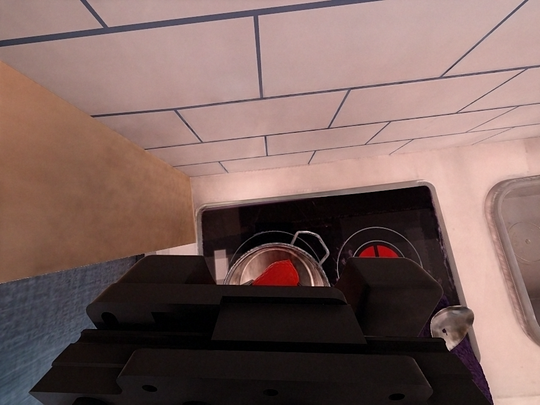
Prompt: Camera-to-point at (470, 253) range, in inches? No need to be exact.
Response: 7 inches

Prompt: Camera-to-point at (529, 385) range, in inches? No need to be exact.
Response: 6 inches

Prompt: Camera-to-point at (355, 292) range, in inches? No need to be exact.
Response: 2 inches

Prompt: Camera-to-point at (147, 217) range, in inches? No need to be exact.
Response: 5 inches

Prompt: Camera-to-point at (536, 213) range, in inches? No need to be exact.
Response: 10 inches

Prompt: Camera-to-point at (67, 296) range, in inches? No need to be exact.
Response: 7 inches

